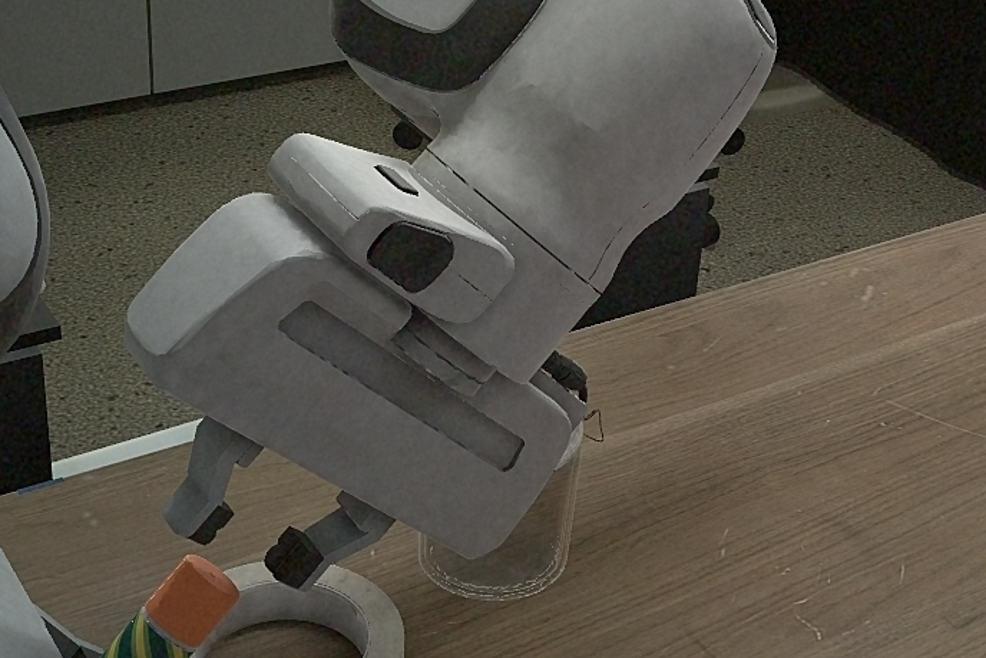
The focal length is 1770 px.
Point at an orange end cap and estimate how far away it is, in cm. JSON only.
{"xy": [187, 592], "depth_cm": 66.9}
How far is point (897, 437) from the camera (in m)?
1.066
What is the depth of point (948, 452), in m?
1.059
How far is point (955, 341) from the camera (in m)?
1.169
